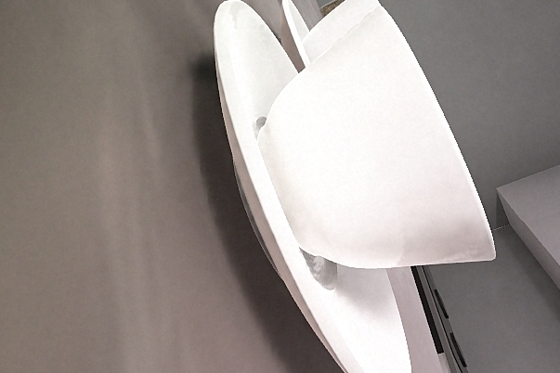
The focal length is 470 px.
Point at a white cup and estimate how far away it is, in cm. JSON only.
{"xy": [348, 199], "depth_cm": 13.0}
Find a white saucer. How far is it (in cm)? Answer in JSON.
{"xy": [332, 298], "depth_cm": 15.4}
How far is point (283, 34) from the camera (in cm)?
29.9
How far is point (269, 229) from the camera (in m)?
0.10
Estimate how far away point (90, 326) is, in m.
0.07
